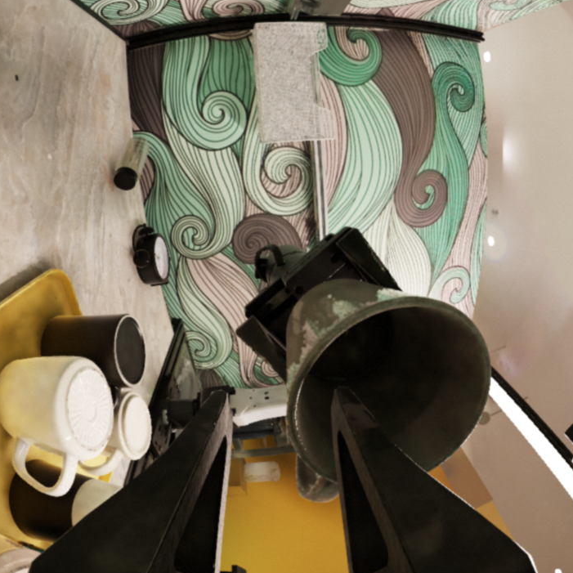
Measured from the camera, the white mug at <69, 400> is 0.19m away.
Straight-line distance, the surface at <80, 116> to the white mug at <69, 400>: 0.39m.
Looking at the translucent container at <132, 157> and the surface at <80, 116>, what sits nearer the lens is the surface at <80, 116>.
